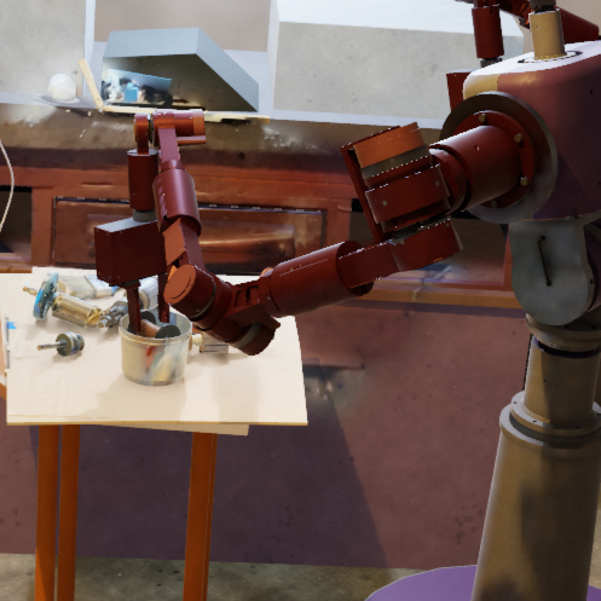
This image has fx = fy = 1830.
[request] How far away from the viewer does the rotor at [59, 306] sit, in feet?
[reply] 9.7 ft
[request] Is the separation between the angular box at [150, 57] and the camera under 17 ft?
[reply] yes
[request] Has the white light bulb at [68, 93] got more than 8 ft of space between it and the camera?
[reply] yes
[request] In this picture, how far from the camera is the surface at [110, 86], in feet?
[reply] 10.6 ft
